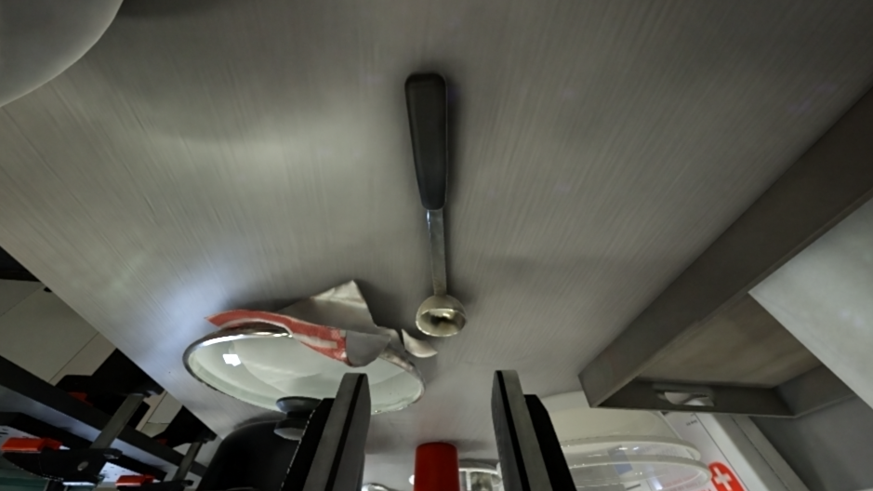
Are the gripper fingertips closer than 0.2 m to the scoop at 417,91? -> Yes.
Would the gripper have to move left or right to meet the red striped towel at 350,342? Reply in plain English. -> The red striped towel at 350,342? left.
Distance from the end of the fingers to the gray tray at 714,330, please. Reply in plain English. -> 0.328 m.
distance camera the red striped towel at 350,342
Reply in plain English. -> 0.221 m or so.
Is it a move to the right to line the TCP up with the point at 491,55? -> Yes.
